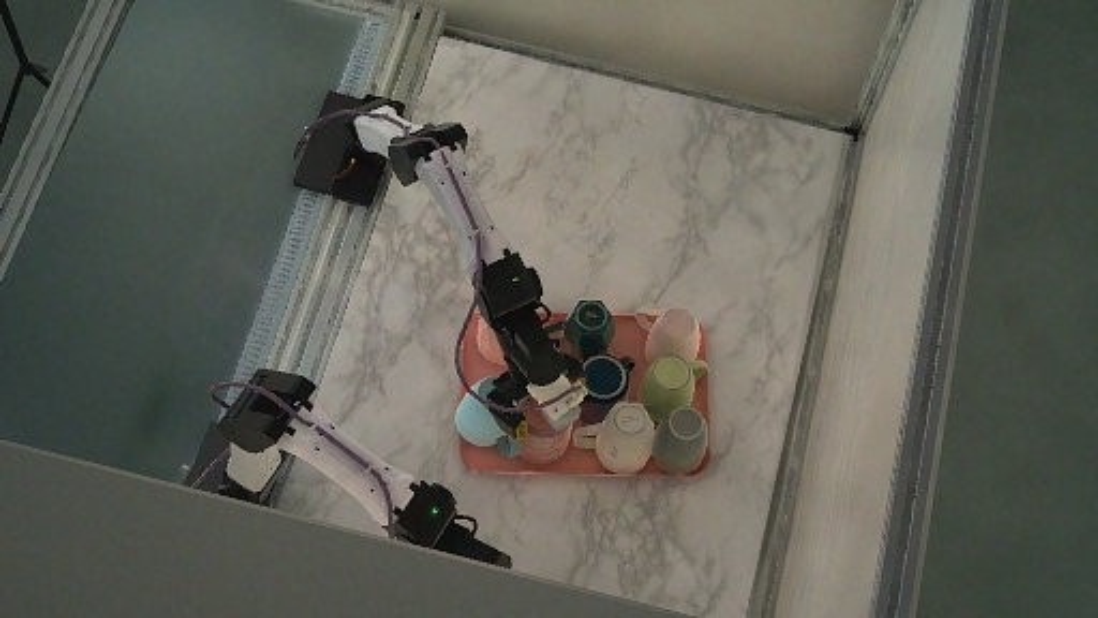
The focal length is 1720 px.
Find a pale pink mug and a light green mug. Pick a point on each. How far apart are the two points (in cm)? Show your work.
Pale pink mug: at (665, 333), depth ~ 258.0 cm
Light green mug: at (668, 389), depth ~ 253.7 cm
Difference across the image ~ 8.2 cm
Depth difference = 258.0 - 253.7 = 4.3 cm
Total distance = sqrt(difference across the image**2 + depth difference**2) = sqrt(8.2**2 + 4.3**2) = 9.3 cm
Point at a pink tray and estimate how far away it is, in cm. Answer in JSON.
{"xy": [573, 455], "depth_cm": 259.3}
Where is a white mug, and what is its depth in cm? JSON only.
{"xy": [616, 436], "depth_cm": 249.8}
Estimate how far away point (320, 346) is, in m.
2.654
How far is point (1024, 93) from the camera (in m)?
3.900
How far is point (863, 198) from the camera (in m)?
2.699
